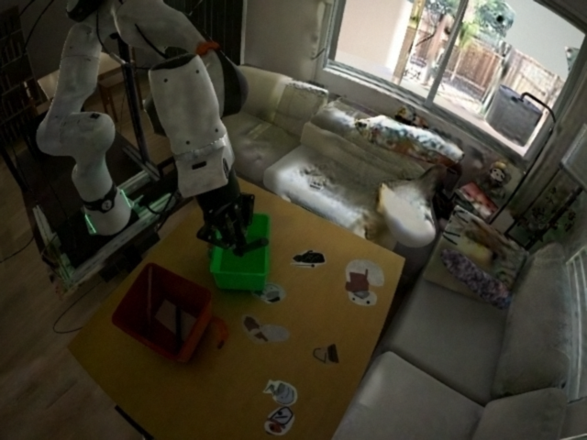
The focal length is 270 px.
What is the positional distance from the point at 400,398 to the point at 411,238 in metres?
0.720

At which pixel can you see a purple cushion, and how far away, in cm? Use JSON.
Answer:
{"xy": [486, 288], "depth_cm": 102.8}

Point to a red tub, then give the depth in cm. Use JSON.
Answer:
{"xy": [134, 320], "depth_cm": 40.1}

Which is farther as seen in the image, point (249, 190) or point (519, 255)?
point (519, 255)

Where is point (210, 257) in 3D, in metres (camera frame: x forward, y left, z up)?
(0.555, 0.177, -0.079)

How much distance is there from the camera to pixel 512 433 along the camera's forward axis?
0.516 meters

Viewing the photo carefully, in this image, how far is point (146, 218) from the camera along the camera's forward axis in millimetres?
804

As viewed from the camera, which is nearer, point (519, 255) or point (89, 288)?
point (519, 255)

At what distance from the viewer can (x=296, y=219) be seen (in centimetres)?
65.1

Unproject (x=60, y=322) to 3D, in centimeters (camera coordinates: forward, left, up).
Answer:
(113.8, 141.7, -62.3)

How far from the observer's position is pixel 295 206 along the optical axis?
2.225 ft

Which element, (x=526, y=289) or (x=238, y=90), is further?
(x=526, y=289)

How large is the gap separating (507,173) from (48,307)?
2.992 metres

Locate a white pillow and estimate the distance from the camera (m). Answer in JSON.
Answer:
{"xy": [417, 222], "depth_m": 1.189}

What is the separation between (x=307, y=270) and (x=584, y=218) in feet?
5.845

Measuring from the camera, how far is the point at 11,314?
3.411ft

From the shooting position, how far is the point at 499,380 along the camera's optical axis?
79.8cm

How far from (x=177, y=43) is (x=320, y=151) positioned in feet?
4.462

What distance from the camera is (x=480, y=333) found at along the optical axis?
100.9 cm

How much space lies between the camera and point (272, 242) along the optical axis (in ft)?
1.968
